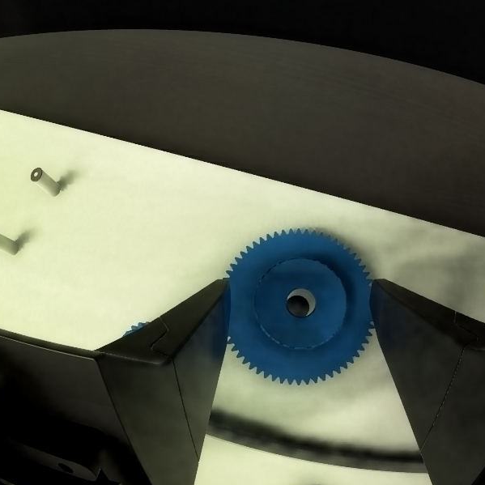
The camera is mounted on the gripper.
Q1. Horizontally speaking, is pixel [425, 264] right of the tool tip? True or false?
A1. true

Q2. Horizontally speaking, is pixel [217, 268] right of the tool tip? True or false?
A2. false

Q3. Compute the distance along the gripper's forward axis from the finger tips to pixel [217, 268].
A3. 3 centimeters from the fingertips.

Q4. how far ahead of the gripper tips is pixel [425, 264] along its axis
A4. 3 centimeters or so.

